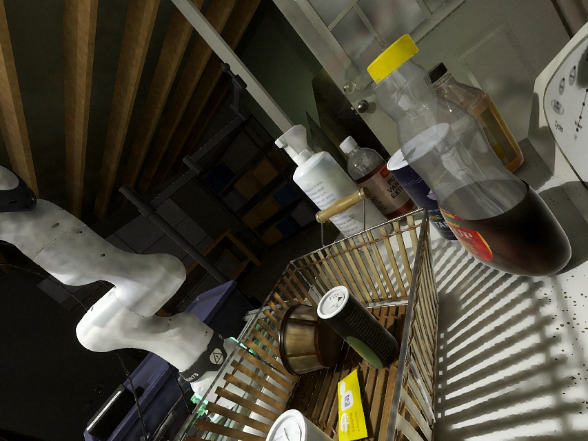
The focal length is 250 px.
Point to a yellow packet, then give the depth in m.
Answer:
[353,408], 0.248 m

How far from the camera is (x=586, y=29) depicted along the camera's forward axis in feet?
0.751

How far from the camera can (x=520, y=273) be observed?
0.232 metres

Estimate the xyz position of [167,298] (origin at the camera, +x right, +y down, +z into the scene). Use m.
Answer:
(-0.295, 0.184, 0.588)

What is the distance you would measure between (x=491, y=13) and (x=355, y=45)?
0.552m

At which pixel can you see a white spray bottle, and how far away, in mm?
(315,174), 437 mm

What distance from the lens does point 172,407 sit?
2.304 ft

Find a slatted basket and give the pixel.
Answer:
(427, 304)

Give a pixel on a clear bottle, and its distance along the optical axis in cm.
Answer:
(492, 213), 21.3 cm

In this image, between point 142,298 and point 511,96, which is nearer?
point 142,298

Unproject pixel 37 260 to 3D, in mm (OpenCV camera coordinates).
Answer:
(-506, 79, 502)

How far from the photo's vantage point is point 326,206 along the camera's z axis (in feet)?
1.516

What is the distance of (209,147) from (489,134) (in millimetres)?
989

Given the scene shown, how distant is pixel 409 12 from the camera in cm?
109.0

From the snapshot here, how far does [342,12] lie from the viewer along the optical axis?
114.8cm

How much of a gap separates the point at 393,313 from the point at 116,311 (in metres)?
0.556

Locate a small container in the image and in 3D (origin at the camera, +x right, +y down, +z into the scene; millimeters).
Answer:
(330, 306), at (39, 91, 263)

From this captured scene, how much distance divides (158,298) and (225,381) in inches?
9.95

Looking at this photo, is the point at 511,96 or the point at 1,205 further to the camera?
the point at 511,96

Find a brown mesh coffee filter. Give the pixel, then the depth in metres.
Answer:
(313, 351), 0.290 metres

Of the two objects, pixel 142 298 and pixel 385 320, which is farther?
pixel 142 298

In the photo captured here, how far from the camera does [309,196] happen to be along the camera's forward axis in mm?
471

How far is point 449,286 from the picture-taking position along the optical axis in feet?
0.954
